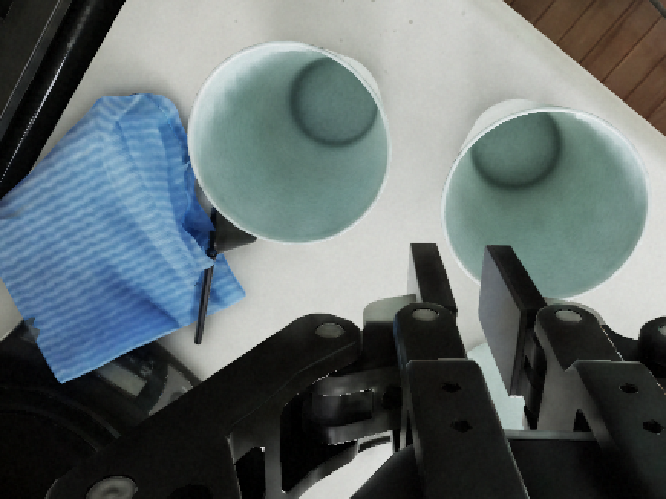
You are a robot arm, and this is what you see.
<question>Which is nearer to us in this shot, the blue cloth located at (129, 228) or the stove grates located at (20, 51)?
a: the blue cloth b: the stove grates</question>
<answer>b: the stove grates</answer>
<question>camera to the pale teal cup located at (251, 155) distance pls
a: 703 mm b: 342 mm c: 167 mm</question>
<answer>b: 342 mm</answer>
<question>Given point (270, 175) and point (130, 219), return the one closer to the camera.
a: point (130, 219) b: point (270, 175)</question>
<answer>b: point (270, 175)</answer>
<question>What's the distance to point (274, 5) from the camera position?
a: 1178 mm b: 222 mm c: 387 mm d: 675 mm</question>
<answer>c: 387 mm</answer>
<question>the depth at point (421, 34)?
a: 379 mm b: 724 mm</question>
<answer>a: 379 mm</answer>
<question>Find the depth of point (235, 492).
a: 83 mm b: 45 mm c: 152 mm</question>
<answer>a: 83 mm</answer>
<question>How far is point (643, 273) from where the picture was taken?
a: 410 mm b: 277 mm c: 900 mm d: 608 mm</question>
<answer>a: 410 mm</answer>
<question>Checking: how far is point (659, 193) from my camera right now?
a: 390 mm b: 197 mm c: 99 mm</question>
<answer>a: 390 mm</answer>
